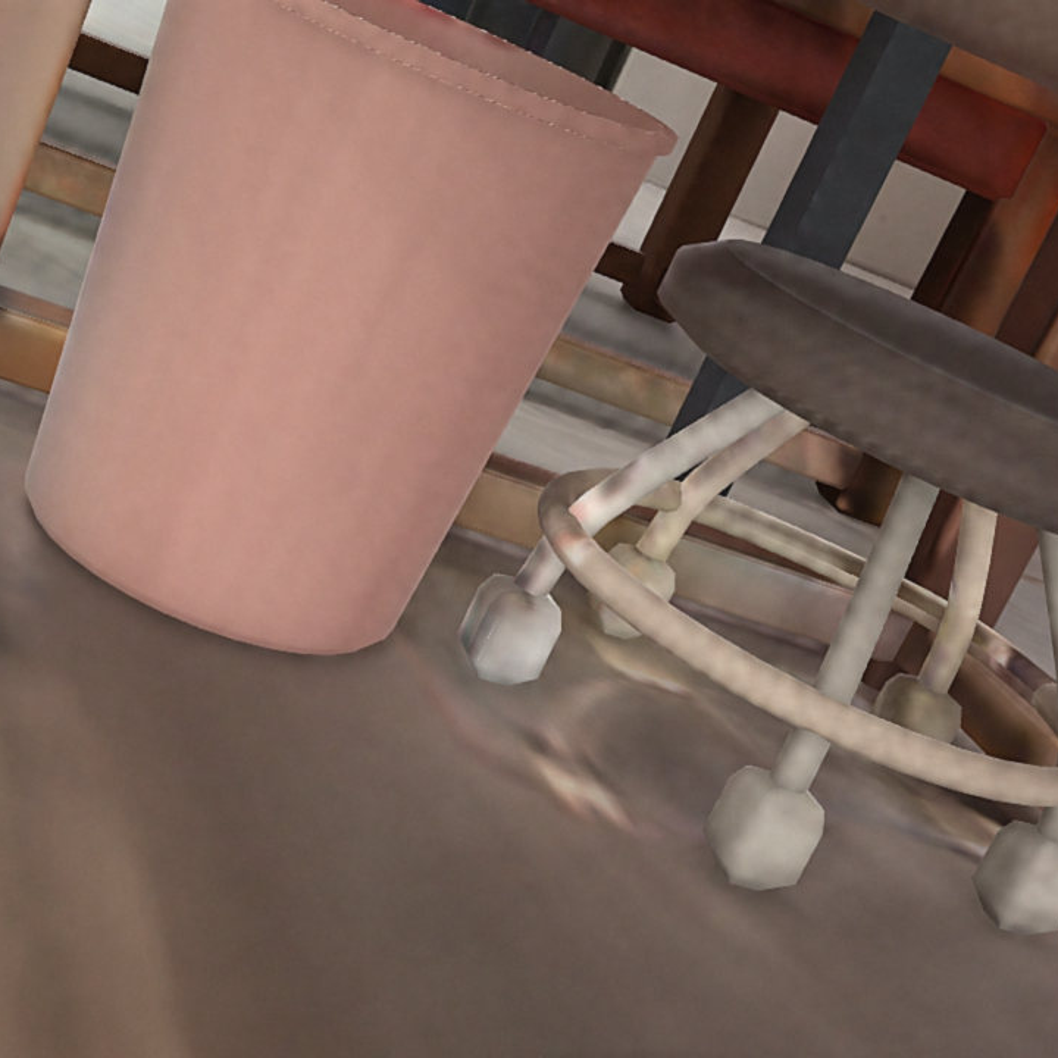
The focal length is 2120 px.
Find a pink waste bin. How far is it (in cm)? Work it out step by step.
Location: (209, 390)
Endpoints: (104, 210), (512, 415)
Size in the image = √((512 − 104)² + (415 − 210)²) = 457 px
True size ≈ 20.8 cm
Depth = focal length × true size / size in the image = 2120 × 20.8 / 457 = 96.5 cm
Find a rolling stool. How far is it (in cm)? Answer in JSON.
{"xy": [860, 388], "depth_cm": 92.1}
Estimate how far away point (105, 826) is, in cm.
76.3
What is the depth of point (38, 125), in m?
1.068
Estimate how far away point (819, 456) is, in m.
1.739
